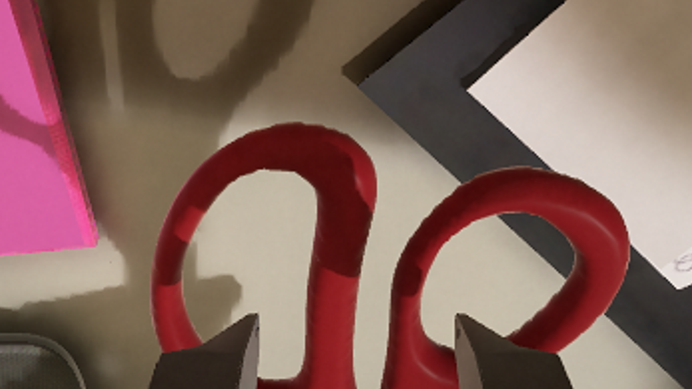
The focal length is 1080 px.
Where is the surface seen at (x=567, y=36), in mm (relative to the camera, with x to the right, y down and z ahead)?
(52, -37, 252)

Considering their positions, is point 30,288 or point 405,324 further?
point 30,288

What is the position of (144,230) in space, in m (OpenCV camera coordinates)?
(-0.056, 0.010, 0.302)

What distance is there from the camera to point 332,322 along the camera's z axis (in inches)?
8.16

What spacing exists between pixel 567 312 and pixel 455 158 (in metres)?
0.08

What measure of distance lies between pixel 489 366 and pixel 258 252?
0.513 ft

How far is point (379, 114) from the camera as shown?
28.0cm

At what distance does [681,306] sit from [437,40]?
108 millimetres

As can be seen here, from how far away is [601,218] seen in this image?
19.3cm

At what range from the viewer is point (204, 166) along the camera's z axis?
0.625 ft

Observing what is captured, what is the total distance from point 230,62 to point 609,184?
0.10 metres

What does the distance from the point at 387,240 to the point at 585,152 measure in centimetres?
6.3

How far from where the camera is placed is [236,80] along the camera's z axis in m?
0.27

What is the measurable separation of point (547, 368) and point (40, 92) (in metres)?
0.16

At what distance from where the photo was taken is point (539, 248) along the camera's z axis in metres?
0.30

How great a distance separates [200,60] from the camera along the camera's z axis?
27.1cm

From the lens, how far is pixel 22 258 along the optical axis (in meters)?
0.31

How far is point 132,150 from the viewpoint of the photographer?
0.29 meters

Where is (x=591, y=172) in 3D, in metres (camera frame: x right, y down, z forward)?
(0.062, -0.006, 0.274)
